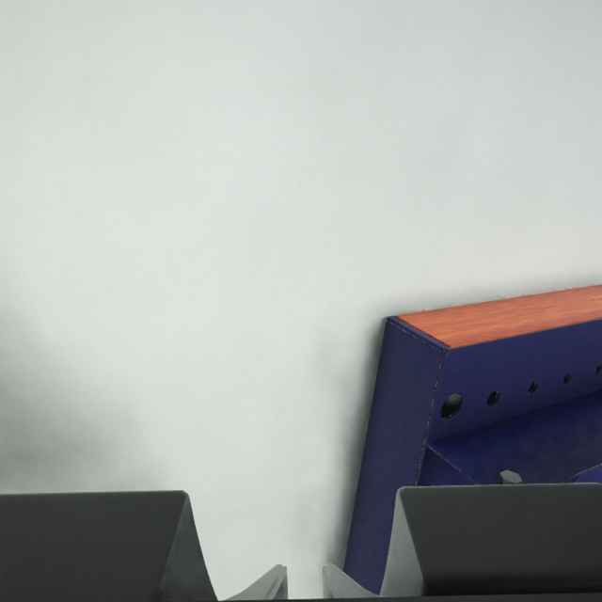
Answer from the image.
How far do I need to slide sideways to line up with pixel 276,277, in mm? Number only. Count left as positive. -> 8
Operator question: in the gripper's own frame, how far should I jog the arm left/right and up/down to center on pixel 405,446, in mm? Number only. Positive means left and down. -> -36, 17
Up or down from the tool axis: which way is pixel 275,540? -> down
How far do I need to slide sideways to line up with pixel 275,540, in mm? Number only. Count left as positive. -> 11
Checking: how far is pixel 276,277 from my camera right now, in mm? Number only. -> 195
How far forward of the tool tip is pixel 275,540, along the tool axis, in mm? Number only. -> 65
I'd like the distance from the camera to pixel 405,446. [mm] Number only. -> 225
